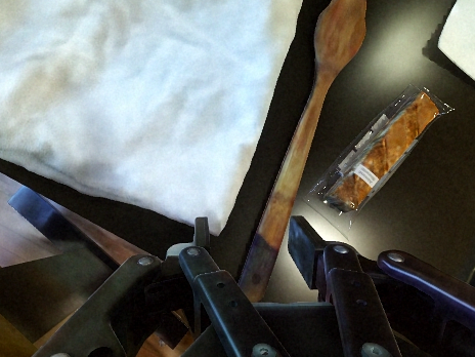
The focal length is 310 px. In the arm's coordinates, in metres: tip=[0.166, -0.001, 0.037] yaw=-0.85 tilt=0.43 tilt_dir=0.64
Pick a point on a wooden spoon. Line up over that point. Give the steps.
Wooden spoon: pixel (339, 44)
Spot straight below the gripper: (225, 228)
Offset right in the image ≈ 0.108 m
Offset up in the image ≈ 0.166 m
Image right, in the arm's axes = (cos(yaw), sin(yaw)) = (cos(-0.85), sin(-0.85)) = (0.660, -0.751)
Image up, in the arm's axes = (-sin(yaw), cos(yaw)) = (0.751, 0.660)
Move = offset right × image right + offset up × image up = 0.108 × (0.660, -0.751) + 0.166 × (0.751, 0.660) = (0.196, 0.028) m
Target = tip + move = (0.166, -0.001) + (0.196, 0.028) = (0.362, 0.027) m
Length of the move = √(0.196² + 0.028²) = 0.198 m
Lined up before the move (within 0.02 m)? 0.198 ≥ 0.02, so no
